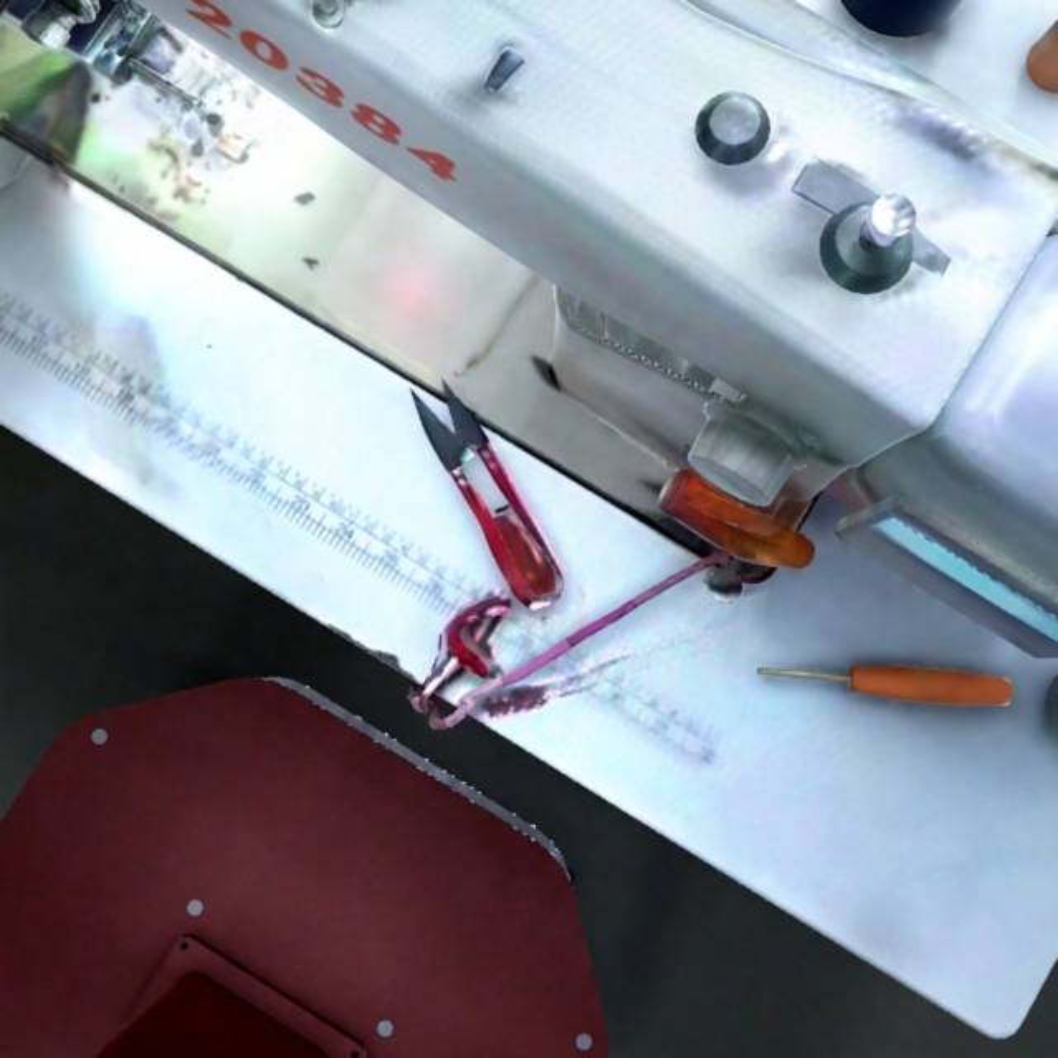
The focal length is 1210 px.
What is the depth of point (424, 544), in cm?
58.4
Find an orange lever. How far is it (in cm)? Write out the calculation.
Location: (751, 534)
Opposite edges: (658, 502), (808, 536)
Span in pixels = √((808 − 658)² + (536 − 502)²) = 154 px
Actual span ≈ 6.6 cm
Depth = focal length × actual span / span in pixels = 1210 × 6.6 / 154 = 51.9 cm
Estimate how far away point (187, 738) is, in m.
0.97
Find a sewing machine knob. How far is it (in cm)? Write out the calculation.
Location: (766, 442)
Opposite edges: (702, 426), (791, 471)
Span in pixels = √((791 − 702)² + (471 − 426)²) = 100 px
Actual span ≈ 3.7 cm
Depth = focal length × actual span / span in pixels = 1210 × 3.7 / 100 = 44.8 cm
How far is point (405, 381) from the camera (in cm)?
59.4
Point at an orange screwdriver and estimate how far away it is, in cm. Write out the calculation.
Location: (957, 688)
Opposite edges: (757, 671), (1011, 692)
Span in pixels = √((1011 − 757)² + (692 − 671)²) = 255 px
Actual span ≈ 11.8 cm
Depth = focal length × actual span / span in pixels = 1210 × 11.8 / 255 = 56.0 cm
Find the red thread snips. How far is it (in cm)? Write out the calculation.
Location: (524, 569)
Opposite edges: (468, 503), (510, 479)
Span in pixels = √((510 − 468)² + (503 − 479)²) = 48 px
Actual span ≈ 2.3 cm
Depth = focal length × actual span / span in pixels = 1210 × 2.3 / 48 = 58.0 cm
